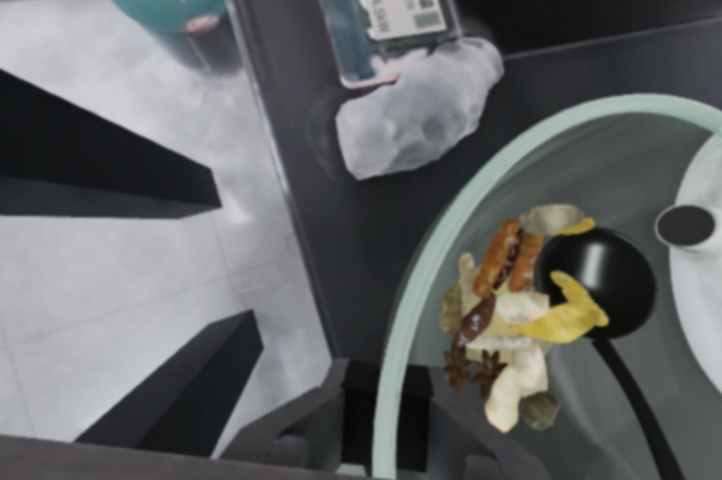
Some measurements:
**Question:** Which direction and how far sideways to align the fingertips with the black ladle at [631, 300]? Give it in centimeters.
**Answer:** Right by 13.6 centimeters.

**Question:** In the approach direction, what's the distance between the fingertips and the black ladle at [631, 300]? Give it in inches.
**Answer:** 2.7 inches.

